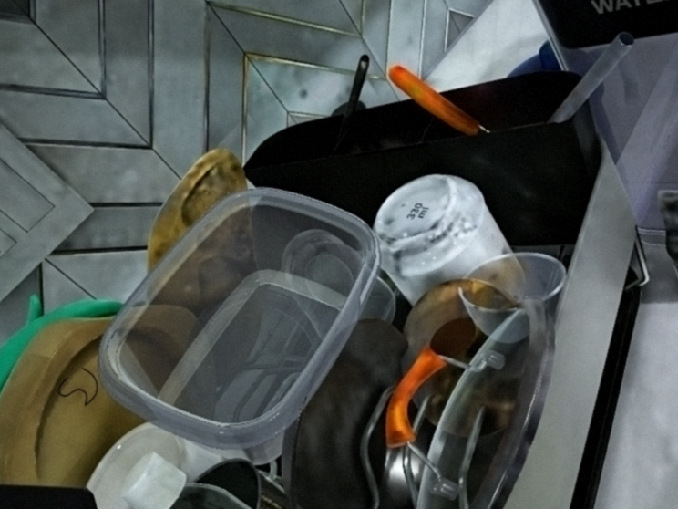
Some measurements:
Query: Depth estimate for the glass pot lid at x=497, y=420, please.
Result: 24.8 cm
Query: How far is the drinking straw at x=595, y=78 from where the picture was taken?
Result: 30.0 cm
Query: How far does the clear container at x=228, y=285 lie from the point of view of this shot?
Result: 39.3 cm
Query: Can you measure the clear container at x=228, y=285 to the glass pot lid at x=497, y=420?
Result: 20.5 cm
Query: The surface at x=87, y=191 or the surface at x=628, y=261, which one's closer?
Result: The surface at x=628, y=261
Query: How far off is the surface at x=5, y=417 from whoever took this picture?
Result: 32.6 cm
Query: Between the surface at x=625, y=343 and the surface at x=449, y=18, how much farther out is the latter?
Result: 47.2 cm
